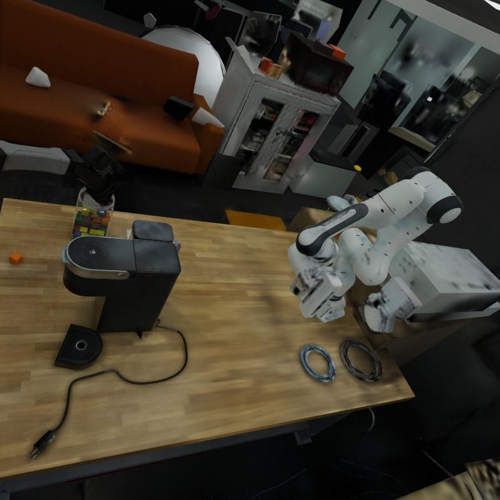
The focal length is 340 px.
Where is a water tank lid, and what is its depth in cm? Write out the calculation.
Location: (146, 228)
Edge pixels: (132, 229), (173, 232)
Size in pixels = √((173 − 132)² + (232 − 229)²) = 41 px
Physical size ≈ 12.2 cm
Distance = focal length × physical size / size in pixels = 340 × 12.2 / 41 = 101.2 cm
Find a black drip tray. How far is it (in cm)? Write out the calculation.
Location: (72, 350)
Edge pixels: (72, 369), (90, 328)
Size in pixels = √((90 − 72)² + (369 − 328)²) = 45 px
Physical size ≈ 12.2 cm
Distance = focal length × physical size / size in pixels = 340 × 12.2 / 45 = 92.2 cm
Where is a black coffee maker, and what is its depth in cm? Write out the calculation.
Location: (120, 302)
Edge pixels: (63, 282), (170, 291)
Size in pixels = √((170 − 63)² + (291 − 282)²) = 107 px
Physical size ≈ 28.3 cm
Distance = focal length × physical size / size in pixels = 340 × 28.3 / 107 = 89.9 cm
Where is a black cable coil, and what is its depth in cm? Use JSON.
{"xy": [354, 341], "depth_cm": 145.8}
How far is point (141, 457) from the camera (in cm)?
140.7
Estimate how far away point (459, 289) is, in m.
1.46
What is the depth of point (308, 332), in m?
1.41
